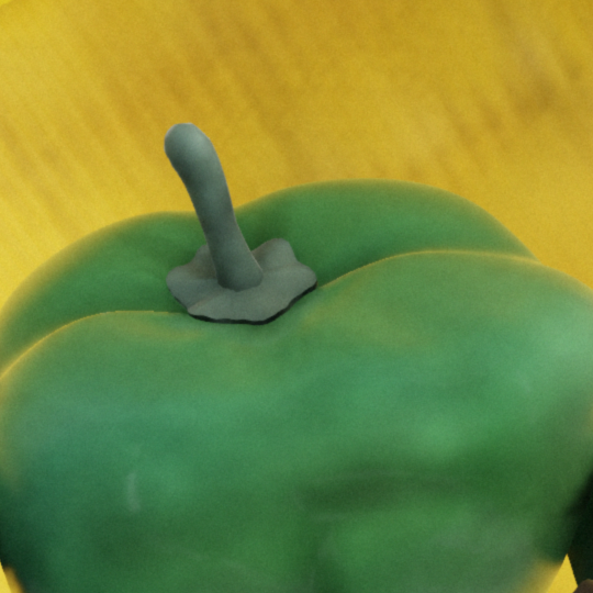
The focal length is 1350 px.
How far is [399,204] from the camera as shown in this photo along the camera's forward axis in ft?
0.59

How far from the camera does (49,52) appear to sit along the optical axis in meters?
0.24

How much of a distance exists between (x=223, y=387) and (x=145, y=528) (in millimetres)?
17

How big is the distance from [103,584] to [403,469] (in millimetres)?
35

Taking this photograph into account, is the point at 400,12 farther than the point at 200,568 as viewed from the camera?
Yes

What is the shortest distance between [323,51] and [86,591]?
5.05 inches

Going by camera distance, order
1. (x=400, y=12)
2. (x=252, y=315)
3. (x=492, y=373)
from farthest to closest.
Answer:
1. (x=400, y=12)
2. (x=252, y=315)
3. (x=492, y=373)

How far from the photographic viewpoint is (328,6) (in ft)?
0.79

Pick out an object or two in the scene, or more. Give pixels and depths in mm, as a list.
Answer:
- green bell pepper (339, 412): 142 mm

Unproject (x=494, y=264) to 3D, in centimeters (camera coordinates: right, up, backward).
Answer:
(2.4, 0.4, -16.2)

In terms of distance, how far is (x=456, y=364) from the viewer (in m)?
0.14

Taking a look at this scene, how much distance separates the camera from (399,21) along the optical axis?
0.798ft

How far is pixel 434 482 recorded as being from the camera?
5.74 inches

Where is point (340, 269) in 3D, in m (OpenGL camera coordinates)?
(0.006, 0.003, -0.174)

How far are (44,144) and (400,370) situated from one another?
129 mm

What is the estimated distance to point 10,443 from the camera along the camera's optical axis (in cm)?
15.0

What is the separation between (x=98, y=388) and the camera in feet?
0.48

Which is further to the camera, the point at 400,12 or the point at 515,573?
the point at 400,12
